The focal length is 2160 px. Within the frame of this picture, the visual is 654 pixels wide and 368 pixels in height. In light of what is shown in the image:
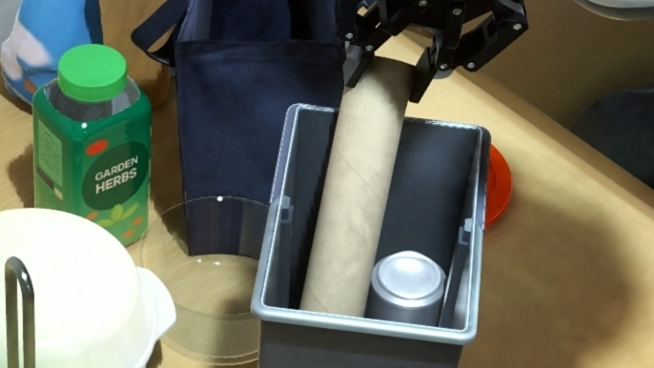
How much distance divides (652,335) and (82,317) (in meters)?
0.536

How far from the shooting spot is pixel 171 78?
2140 millimetres

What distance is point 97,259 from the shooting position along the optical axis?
1747 mm

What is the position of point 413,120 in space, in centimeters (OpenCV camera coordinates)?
(6.3, -4.6, 157.6)

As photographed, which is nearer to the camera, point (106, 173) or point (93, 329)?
point (93, 329)

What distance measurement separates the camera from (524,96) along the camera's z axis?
240.3 cm

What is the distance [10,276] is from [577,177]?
730mm

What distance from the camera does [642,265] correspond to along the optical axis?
6.540 feet

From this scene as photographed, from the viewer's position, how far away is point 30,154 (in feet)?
6.704

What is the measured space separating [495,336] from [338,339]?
496 millimetres

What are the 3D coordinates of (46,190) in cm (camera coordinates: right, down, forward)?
(-24.8, 0.5, 191.2)

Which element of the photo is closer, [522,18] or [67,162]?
[522,18]

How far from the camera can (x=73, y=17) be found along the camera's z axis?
2.000m

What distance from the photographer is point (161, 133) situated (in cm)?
207.9

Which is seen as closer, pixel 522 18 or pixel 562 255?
pixel 522 18

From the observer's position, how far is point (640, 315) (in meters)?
1.946

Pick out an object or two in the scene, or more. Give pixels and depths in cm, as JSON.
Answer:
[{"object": "metal paper towel holder", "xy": [13, 272], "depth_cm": 151.6}, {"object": "cardboard tube", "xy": [354, 181], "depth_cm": 151.5}]

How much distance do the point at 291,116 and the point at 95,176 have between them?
348 millimetres
